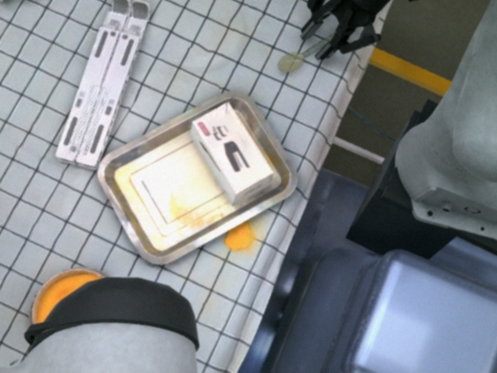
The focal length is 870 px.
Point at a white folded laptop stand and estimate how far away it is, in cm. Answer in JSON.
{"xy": [88, 152], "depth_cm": 126.8}
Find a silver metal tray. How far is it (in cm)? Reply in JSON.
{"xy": [159, 205], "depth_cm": 126.8}
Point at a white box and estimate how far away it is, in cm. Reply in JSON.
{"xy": [229, 155], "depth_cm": 123.6}
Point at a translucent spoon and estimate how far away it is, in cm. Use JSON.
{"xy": [283, 63], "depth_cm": 134.0}
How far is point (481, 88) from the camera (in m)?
0.902
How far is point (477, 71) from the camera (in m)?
0.906
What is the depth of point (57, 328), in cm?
59.2
